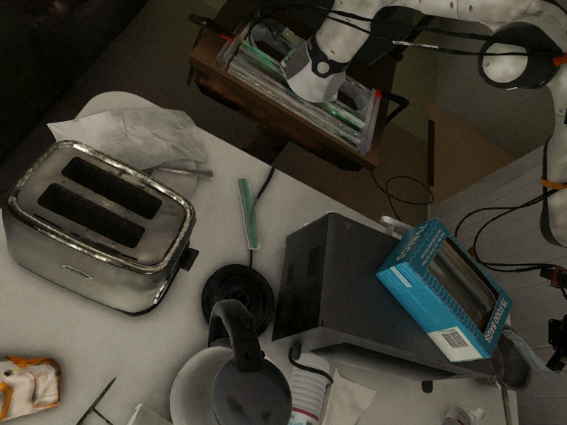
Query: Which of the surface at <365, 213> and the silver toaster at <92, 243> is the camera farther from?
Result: The surface at <365, 213>.
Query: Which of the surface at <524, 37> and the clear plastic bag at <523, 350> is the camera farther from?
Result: The clear plastic bag at <523, 350>.
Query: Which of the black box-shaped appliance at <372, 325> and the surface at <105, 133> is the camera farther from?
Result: The surface at <105, 133>.
